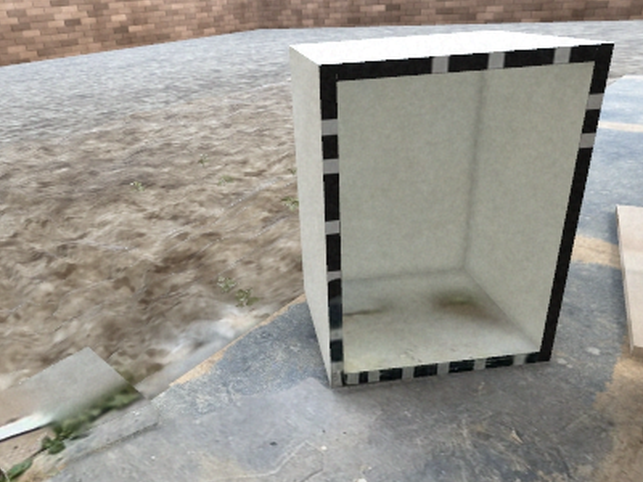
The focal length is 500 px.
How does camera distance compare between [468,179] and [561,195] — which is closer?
[561,195]

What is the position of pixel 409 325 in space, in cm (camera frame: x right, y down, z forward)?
(14.2, 13.7, 83.2)

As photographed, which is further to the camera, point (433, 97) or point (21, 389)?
point (433, 97)

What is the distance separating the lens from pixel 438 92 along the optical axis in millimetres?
838

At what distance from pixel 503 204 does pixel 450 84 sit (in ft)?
0.70

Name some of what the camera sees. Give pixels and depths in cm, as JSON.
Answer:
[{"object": "open white taped carcass", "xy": [394, 172], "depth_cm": 88.8}]

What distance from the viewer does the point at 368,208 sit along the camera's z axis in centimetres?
91.0

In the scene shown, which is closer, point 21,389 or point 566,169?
point 566,169

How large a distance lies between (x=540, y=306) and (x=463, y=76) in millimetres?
381

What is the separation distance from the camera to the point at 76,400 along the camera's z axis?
0.69 metres

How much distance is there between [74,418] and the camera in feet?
2.16

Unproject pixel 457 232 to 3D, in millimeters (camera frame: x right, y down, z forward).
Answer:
(253, -17, 959)

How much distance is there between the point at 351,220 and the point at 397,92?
0.767 ft

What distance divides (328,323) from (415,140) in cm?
36.8

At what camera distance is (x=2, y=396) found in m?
0.71

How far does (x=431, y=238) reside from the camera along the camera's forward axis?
0.96 metres

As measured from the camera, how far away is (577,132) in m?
0.63

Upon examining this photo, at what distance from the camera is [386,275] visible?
978 mm
